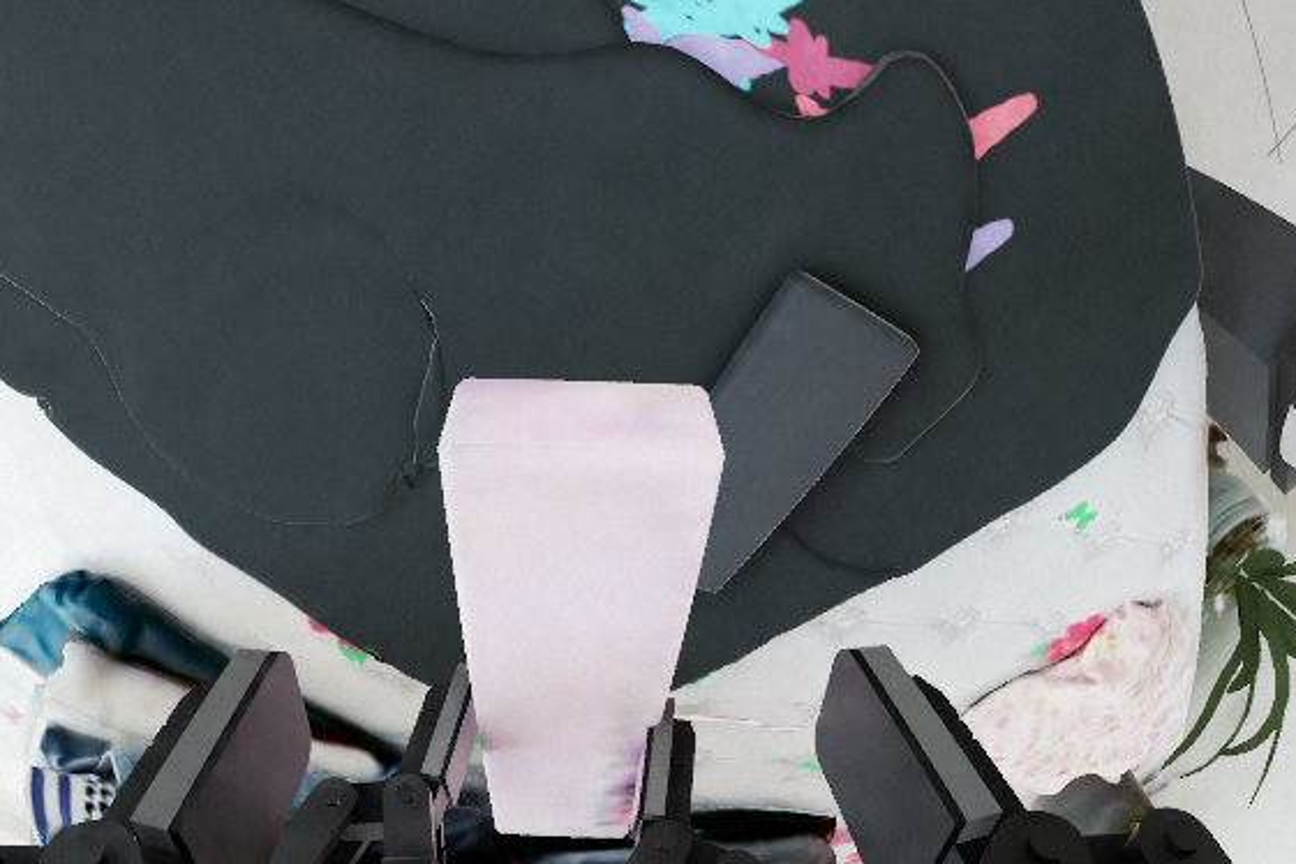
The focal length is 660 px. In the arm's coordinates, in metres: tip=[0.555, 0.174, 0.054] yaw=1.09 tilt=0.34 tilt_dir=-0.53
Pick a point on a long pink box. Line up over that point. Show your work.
Long pink box: pixel (599, 638)
Spot straight below the gripper: (565, 533)
Offset right in the image ≈ 0.008 m
Offset up in the image ≈ -0.032 m
Image right, in the arm's axes = (cos(yaw), sin(yaw)) = (cos(1.09), sin(1.09)) = (0.462, 0.887)
Image up, in the arm's axes = (-sin(yaw), cos(yaw)) = (-0.887, 0.462)
Move = offset right · image right + offset up · image up = 0.008 · (0.462, 0.887) + (-0.032) · (-0.887, 0.462) = (0.032, -0.008) m
Target = tip + move = (0.555, 0.174) + (0.032, -0.008) = (0.587, 0.166) m
Distance to move = √(0.032² + (-0.008)²) = 0.033 m
Already lined up (within 0.02 m)? 0.033 ≥ 0.02, so no
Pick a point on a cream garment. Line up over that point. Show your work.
Cream garment: pixel (130, 703)
Spot straight below the gripper: (565, 533)
Offset right in the image ≈ -0.296 m
Offset up in the image ≈ -0.284 m
Image right, in the arm's axes = (cos(yaw), sin(yaw)) = (cos(1.09), sin(1.09)) = (0.462, 0.887)
Image up, in the arm's axes = (-sin(yaw), cos(yaw)) = (-0.887, 0.462)
Move = offset right · image right + offset up · image up = -0.296 · (0.462, 0.887) + (-0.284) · (-0.887, 0.462) = (0.115, -0.394) m
Target = tip + move = (0.555, 0.174) + (0.115, -0.394) = (0.670, -0.220) m
Distance to move = √(0.115² + (-0.394)²) = 0.410 m
Already lined up (within 0.02 m)? 0.410 ≥ 0.02, so no
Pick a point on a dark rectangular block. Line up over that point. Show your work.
Dark rectangular block: pixel (795, 400)
Spot straight below the gripper: (565, 533)
Offset right in the image ≈ 0.096 m
Offset up in the image ≈ -0.059 m (measured parallel to the ground, though from here the point appears above the landing spot)
Image right, in the arm's axes = (cos(yaw), sin(yaw)) = (cos(1.09), sin(1.09)) = (0.462, 0.887)
Image up, in the arm's axes = (-sin(yaw), cos(yaw)) = (-0.887, 0.462)
Move = offset right · image right + offset up · image up = 0.096 · (0.462, 0.887) + (-0.059) · (-0.887, 0.462) = (0.097, 0.058) m
Target = tip + move = (0.555, 0.174) + (0.097, 0.058) = (0.652, 0.232) m
Distance to move = √(0.097² + 0.058²) = 0.113 m
Already lined up (within 0.02 m)? 0.113 ≥ 0.02, so no
